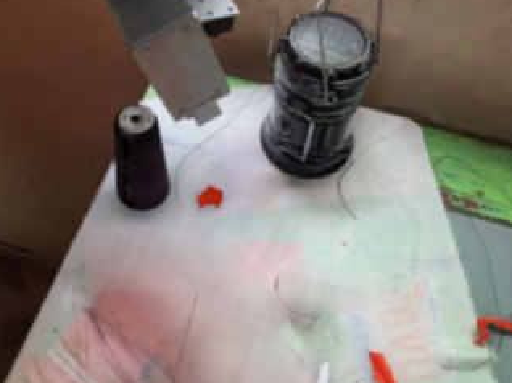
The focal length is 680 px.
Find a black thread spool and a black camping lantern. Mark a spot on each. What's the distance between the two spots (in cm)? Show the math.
Black thread spool: at (140, 174), depth ≈ 59.3 cm
Black camping lantern: at (305, 105), depth ≈ 58.8 cm
Offset across the image ≈ 15.4 cm
Depth offset = 59.3 - 58.8 = 0.5 cm
Total distance = sqrt(offset across the image^2 + depth offset^2) = sqrt(15.4^2 + 0.5^2) = 15.4 cm
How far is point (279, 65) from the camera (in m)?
0.58
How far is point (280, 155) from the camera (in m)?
0.66
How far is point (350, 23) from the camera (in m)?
0.59
